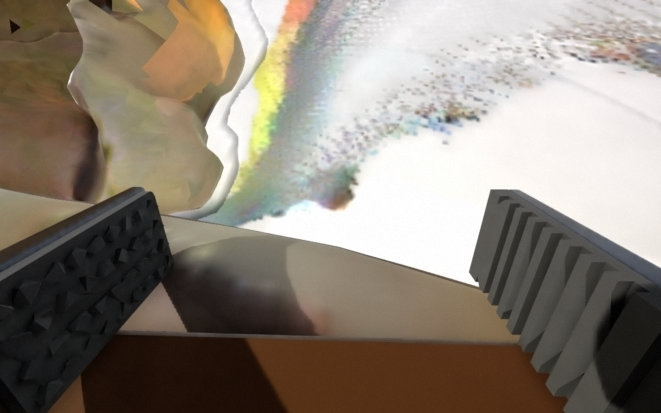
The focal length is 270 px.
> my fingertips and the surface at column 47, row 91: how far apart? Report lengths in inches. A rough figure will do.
11
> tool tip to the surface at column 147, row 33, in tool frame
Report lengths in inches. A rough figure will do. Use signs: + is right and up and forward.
[-6, 3, 8]
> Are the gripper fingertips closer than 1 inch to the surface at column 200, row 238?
Nope.
